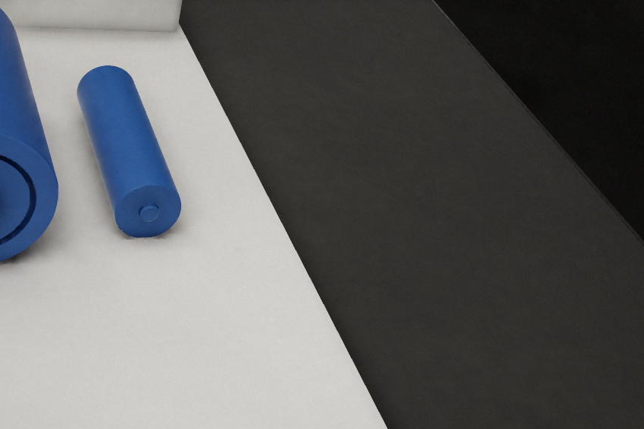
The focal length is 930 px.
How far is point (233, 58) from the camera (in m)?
0.290
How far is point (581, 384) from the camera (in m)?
0.206
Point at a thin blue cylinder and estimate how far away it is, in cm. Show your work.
Location: (134, 151)
Endpoints: (97, 163), (156, 139)
Span in pixels = √((156 - 97)² + (163 - 139)²) = 64 px
Real span ≈ 1.4 cm
Distance from the camera = focal length · real span / span in pixels = 930 · 1.4 / 64 = 20.3 cm
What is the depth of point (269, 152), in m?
0.253
